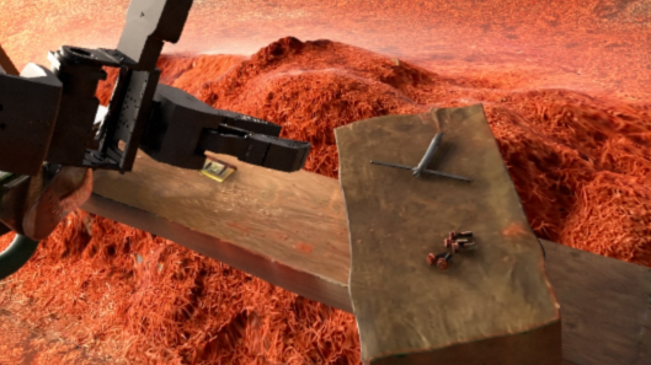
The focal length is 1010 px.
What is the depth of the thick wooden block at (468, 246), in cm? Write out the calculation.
True size ≈ 18.4 cm
Endpoints: (350, 266), (536, 235)
Size in pixels = √((536 − 350)² + (266 − 235)²) = 189 px
Depth = focal length × true size / size in pixels = 1010 × 18.4 / 189 = 98.3 cm
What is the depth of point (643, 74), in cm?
241.9
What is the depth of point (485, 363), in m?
0.921
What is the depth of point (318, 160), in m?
1.871
